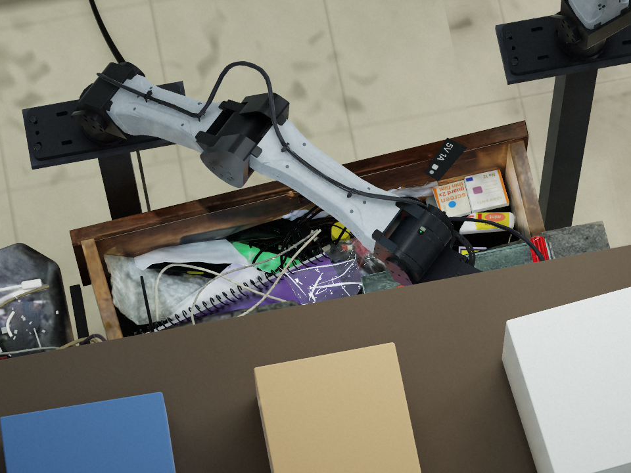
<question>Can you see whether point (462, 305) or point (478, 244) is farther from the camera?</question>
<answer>Point (478, 244)</answer>
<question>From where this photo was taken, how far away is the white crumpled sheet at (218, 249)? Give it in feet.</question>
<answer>Approximately 14.1 feet</answer>
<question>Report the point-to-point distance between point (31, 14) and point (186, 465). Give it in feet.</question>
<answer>Approximately 5.9 feet</answer>
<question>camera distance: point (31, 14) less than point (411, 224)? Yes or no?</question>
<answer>No</answer>
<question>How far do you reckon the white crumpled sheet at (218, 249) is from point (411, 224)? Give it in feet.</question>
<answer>Approximately 1.9 feet</answer>
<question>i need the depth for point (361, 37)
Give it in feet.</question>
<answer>Approximately 16.8 feet</answer>
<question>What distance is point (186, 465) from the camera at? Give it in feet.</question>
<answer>Approximately 11.3 feet</answer>
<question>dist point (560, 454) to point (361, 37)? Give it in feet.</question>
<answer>Approximately 6.2 feet</answer>
